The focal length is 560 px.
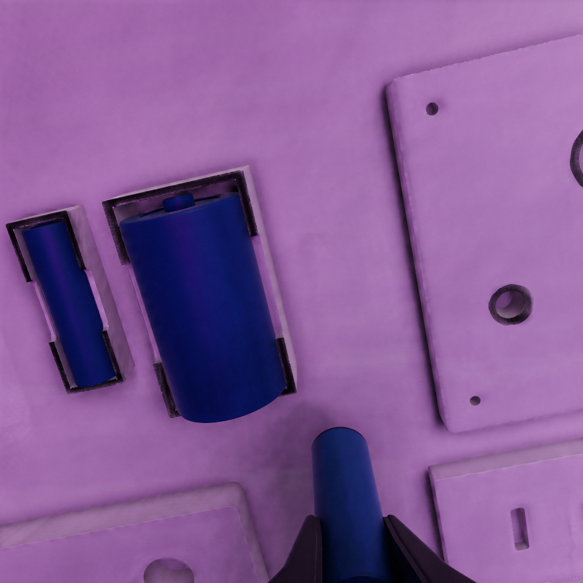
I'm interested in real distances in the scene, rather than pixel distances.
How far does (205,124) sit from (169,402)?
0.270 ft

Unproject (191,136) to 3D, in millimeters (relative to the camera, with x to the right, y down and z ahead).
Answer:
(-29, -45, 164)

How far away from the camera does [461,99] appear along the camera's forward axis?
15.2 cm

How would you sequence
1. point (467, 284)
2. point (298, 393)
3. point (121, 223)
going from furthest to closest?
point (298, 393) → point (467, 284) → point (121, 223)

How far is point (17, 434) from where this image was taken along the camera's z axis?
192 millimetres

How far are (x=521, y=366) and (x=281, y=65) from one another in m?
0.115

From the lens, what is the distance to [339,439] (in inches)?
5.73

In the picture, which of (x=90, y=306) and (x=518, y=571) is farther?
(x=518, y=571)

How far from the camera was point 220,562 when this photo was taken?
18.9 centimetres

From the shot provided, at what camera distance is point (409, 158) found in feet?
0.512

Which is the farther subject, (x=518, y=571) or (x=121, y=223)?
(x=518, y=571)

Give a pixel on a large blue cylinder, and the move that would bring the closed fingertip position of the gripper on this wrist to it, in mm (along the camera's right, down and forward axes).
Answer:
[212,250], offset (-34, -67, 16)

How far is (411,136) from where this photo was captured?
0.155 metres

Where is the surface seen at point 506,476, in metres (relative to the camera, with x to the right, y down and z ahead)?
(0.071, 0.061, 0.184)

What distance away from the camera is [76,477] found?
0.197 m

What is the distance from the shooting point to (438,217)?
0.527 ft

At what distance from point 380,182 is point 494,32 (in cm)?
5.1

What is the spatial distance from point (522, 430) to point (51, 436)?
16.1cm
